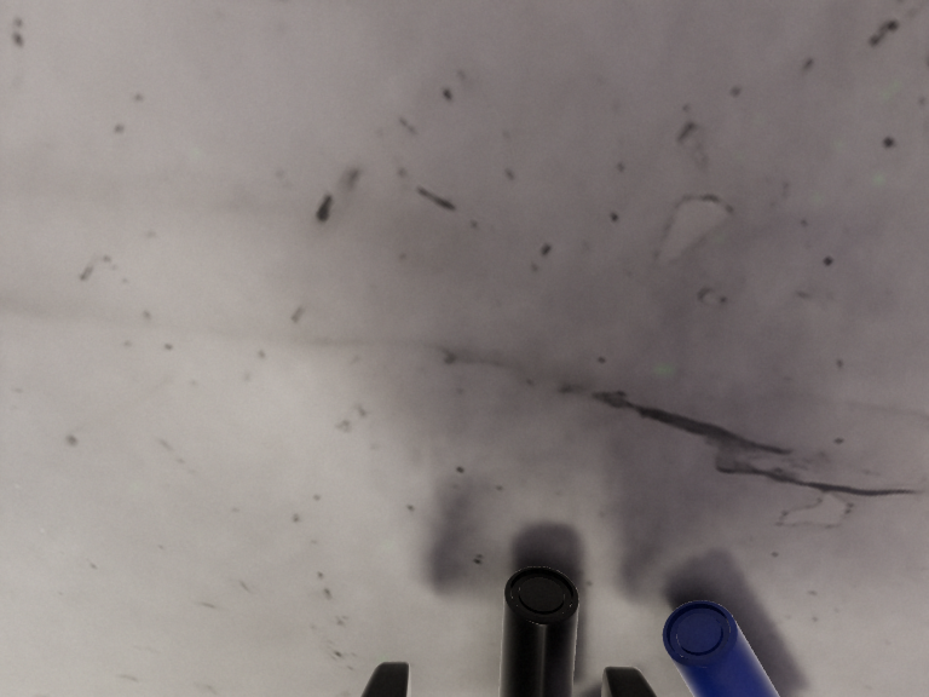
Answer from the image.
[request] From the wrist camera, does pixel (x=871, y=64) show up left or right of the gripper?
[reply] right
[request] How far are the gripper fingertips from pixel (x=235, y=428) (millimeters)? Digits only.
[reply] 64
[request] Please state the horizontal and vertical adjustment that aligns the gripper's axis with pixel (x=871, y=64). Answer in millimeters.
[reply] right 43, then up 93
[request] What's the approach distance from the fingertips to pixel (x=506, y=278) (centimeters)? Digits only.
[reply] 2
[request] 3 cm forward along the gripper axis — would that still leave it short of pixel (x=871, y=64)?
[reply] nope
